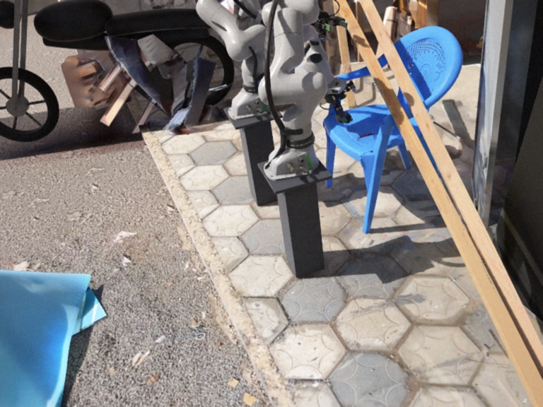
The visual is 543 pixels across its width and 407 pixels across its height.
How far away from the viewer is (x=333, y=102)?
2.560 metres

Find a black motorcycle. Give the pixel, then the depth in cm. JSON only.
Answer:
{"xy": [134, 59], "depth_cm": 374.1}

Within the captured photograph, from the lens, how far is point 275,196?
2994 millimetres

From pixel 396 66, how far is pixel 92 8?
2.132m

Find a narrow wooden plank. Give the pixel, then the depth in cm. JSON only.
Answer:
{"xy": [497, 307], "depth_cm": 179.7}

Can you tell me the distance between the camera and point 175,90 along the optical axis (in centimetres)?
387.1

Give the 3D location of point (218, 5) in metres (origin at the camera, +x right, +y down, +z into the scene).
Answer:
(-0.240, -0.904, 2.573)

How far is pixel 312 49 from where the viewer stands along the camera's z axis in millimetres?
2545

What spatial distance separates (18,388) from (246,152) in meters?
1.462

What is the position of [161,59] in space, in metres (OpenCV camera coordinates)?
(-0.736, -0.964, 3.781)

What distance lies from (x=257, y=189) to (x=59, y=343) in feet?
3.926

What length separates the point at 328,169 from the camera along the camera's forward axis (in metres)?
2.996

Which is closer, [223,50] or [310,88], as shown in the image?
[310,88]

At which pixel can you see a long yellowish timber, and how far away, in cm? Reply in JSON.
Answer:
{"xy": [342, 30], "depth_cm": 367.8}

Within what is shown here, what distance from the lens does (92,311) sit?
2.570 metres

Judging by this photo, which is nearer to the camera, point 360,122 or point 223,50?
point 360,122

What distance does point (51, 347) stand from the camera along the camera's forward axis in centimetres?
230.1

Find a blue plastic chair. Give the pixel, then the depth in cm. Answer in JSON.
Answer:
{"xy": [337, 132], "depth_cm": 268.3}

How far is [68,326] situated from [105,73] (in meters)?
2.071

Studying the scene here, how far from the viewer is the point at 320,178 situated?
2.198 metres

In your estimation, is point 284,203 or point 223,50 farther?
point 223,50
